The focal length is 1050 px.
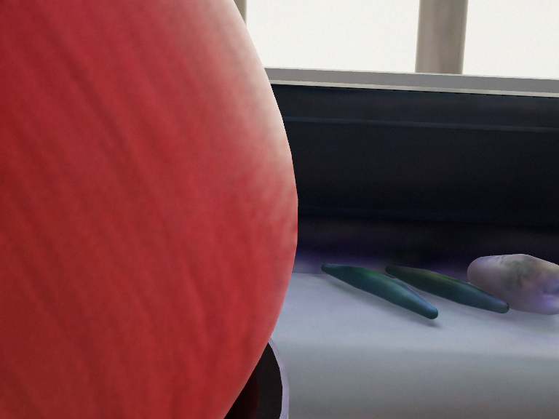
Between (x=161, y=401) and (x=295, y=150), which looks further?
(x=295, y=150)

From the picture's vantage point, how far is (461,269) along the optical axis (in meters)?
0.39

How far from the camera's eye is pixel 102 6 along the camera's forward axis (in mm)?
156

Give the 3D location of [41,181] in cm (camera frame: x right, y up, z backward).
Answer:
(-3.3, 0.4, -14.4)

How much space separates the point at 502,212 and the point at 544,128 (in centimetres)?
3.4

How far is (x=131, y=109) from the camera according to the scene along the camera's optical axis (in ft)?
0.52

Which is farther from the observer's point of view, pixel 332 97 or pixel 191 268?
pixel 332 97

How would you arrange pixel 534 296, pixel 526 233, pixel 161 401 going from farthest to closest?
pixel 526 233, pixel 534 296, pixel 161 401

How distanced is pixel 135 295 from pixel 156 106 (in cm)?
2.9

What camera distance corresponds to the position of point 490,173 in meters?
0.38

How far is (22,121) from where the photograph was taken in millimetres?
142

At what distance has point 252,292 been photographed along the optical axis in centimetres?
18.1

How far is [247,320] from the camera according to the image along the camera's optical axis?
0.18 meters

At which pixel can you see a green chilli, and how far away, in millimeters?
[474, 297], 360 millimeters

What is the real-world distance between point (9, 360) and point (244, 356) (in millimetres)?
50

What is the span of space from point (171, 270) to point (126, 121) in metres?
0.02

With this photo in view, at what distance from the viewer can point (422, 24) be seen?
1.649ft

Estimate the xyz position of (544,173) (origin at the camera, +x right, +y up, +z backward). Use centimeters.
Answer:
(9.6, 1.3, -38.1)
